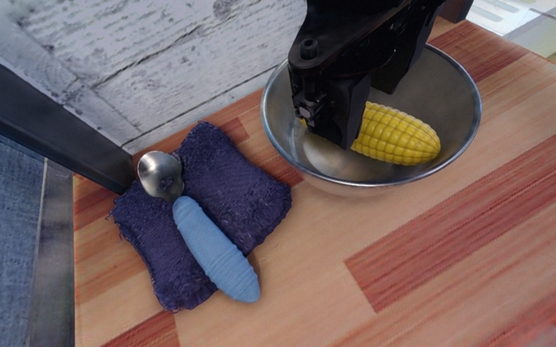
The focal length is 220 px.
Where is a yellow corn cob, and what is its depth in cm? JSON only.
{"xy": [384, 124], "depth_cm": 12.1}
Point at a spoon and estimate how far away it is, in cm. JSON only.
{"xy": [226, 267], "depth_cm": 12.6}
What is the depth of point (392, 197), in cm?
14.3
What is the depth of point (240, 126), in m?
0.195
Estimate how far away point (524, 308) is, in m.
0.108
